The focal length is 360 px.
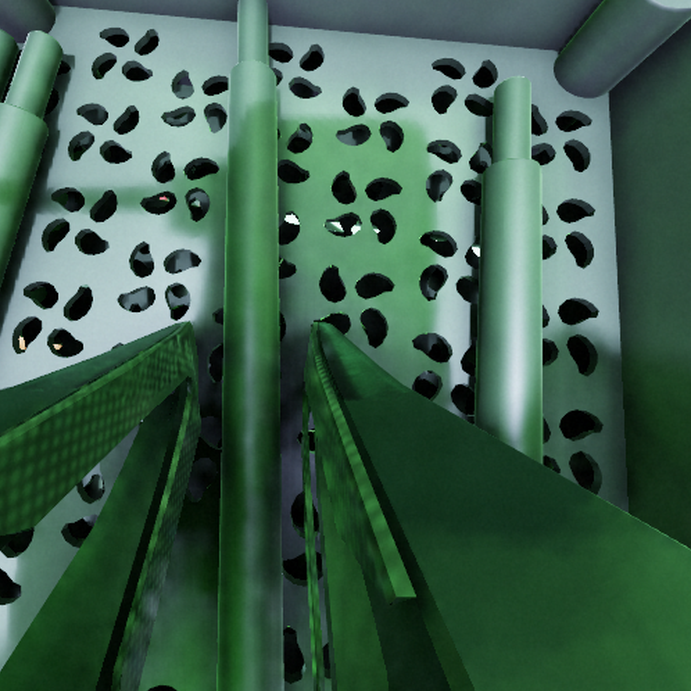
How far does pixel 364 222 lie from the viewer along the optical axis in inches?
3.35

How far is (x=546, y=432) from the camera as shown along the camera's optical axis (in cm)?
9.0

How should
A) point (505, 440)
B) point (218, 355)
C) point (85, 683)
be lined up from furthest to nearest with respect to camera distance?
point (218, 355)
point (505, 440)
point (85, 683)

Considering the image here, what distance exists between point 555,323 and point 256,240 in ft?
0.228

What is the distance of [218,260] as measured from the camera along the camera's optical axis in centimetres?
8.0

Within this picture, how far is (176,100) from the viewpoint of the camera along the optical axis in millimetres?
80

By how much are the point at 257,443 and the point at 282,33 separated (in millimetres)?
104

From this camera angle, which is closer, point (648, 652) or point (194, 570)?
point (648, 652)

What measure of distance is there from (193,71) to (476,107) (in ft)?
0.296

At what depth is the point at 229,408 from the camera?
7.0cm

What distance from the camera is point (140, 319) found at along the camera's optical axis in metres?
0.077

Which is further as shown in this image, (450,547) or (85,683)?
(85,683)

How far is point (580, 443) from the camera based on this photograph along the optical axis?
8.9 centimetres

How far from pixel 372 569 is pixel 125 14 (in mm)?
135

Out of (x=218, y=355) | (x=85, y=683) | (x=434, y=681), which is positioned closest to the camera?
(x=434, y=681)

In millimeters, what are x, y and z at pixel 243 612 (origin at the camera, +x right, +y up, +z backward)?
(-19, -43, -68)

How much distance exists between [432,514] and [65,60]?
13.0 centimetres

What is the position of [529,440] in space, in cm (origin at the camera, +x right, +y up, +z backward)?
(3.1, -1.5, -7.6)

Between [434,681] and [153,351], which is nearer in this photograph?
[434,681]

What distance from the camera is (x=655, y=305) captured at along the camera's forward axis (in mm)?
83

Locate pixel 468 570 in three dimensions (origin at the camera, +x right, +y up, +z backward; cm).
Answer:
(0.5, -1.0, -2.0)

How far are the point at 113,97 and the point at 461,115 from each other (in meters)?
0.092

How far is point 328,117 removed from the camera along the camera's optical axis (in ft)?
0.278
